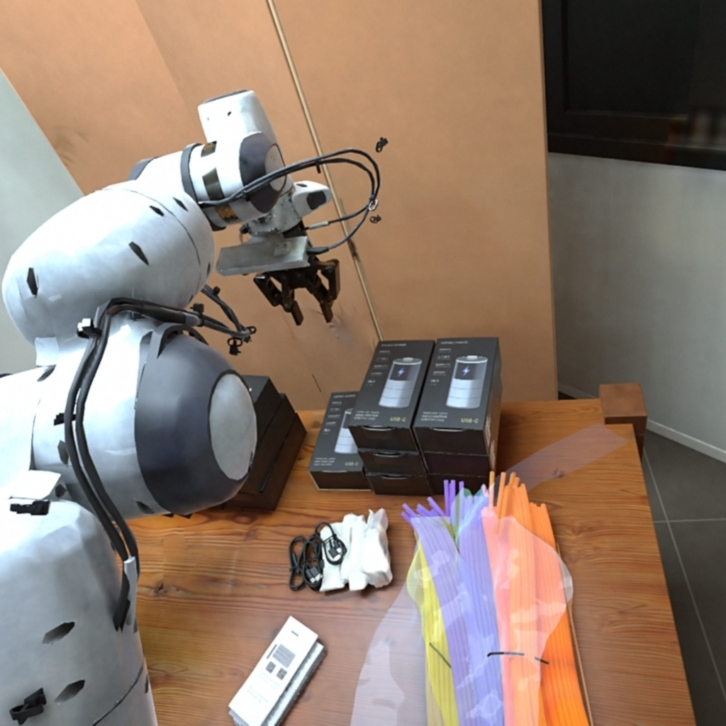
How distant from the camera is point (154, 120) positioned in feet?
4.11

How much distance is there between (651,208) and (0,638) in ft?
4.50

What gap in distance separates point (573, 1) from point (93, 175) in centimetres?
119.4

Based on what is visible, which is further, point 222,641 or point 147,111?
point 147,111

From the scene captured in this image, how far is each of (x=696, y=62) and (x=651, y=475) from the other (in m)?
1.09

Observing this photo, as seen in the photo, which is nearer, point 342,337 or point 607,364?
point 342,337

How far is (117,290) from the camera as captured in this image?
0.34 meters

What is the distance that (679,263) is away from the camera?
126.2 centimetres

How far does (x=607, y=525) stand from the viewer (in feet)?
2.55

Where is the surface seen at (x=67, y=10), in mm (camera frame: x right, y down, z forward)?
(-615, -734, 1115)

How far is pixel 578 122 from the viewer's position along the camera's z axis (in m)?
1.23

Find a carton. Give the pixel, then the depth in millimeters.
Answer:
[388, 434], 791 millimeters

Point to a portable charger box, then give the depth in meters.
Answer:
(478, 362), 0.823 meters

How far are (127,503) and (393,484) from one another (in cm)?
61.0

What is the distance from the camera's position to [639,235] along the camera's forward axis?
4.235ft

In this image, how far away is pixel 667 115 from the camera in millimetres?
1096

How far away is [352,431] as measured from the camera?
81.7 cm

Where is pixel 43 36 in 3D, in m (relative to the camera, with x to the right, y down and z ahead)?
(-0.692, -0.708, 1.159)
